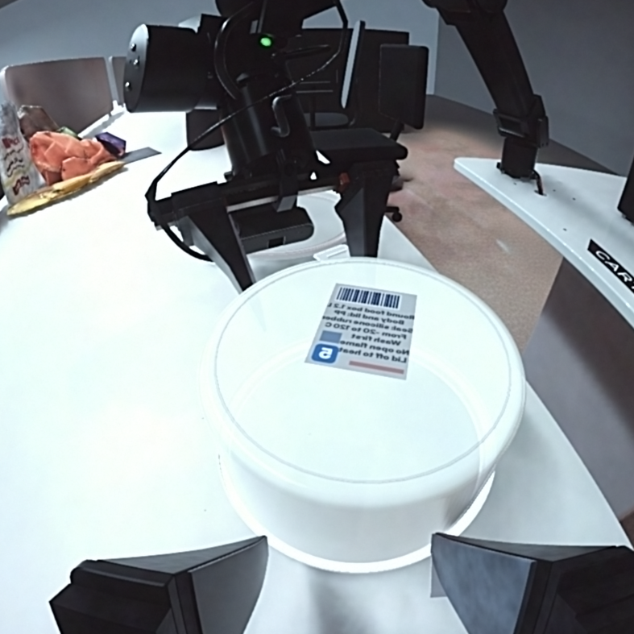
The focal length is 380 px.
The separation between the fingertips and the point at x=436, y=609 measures 6 centimetres.
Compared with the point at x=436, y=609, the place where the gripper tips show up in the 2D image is higher.
